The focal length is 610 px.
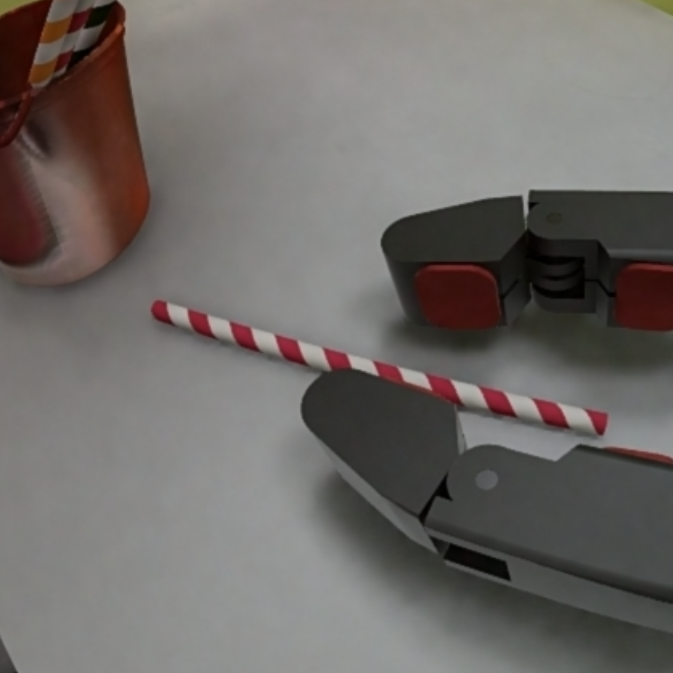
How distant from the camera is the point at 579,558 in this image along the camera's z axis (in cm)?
13.3

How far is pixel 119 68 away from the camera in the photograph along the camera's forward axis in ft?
0.79

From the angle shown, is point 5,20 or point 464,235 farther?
point 5,20

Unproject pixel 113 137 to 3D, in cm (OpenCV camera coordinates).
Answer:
(-10.3, -8.5, 25.1)

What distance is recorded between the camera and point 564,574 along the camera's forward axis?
0.14 metres

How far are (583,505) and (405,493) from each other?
4.7 cm

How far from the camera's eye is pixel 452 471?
0.521ft

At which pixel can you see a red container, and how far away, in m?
[26,148], 0.222 m

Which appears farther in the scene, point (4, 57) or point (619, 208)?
point (4, 57)

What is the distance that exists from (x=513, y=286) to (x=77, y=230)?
0.19 m

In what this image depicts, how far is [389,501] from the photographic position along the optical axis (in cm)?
16.2

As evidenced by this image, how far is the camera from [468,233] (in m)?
0.21

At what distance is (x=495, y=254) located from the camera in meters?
0.20

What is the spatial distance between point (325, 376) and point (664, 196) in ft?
0.45

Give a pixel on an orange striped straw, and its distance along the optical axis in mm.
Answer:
(47, 58), 193 mm

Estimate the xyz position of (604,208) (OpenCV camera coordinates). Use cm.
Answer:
(9.6, -4.5, 19.9)

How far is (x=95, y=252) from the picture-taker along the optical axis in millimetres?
278

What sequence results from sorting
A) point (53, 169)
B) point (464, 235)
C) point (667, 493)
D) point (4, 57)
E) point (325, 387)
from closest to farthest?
point (667, 493) < point (325, 387) < point (464, 235) < point (53, 169) < point (4, 57)

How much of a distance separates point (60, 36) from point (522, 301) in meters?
0.20
